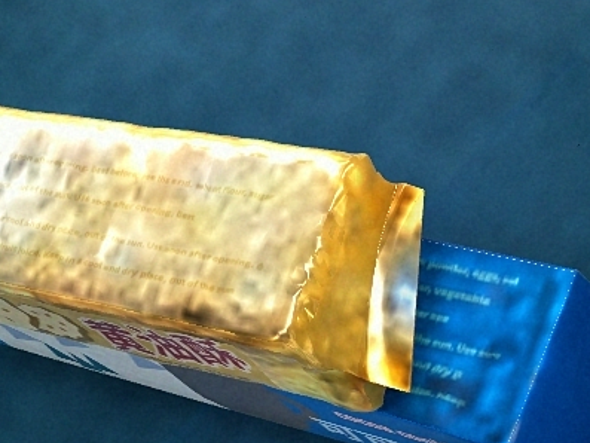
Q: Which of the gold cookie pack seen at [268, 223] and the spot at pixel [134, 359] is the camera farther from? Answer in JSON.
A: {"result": "spot at pixel [134, 359]"}
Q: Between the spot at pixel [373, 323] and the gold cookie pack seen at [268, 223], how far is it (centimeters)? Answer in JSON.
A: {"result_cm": 3.7}
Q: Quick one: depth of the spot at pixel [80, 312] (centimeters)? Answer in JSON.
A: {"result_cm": 51.6}
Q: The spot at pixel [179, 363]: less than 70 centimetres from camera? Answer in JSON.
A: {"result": true}
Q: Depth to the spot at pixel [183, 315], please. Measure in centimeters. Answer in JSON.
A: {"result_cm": 49.0}
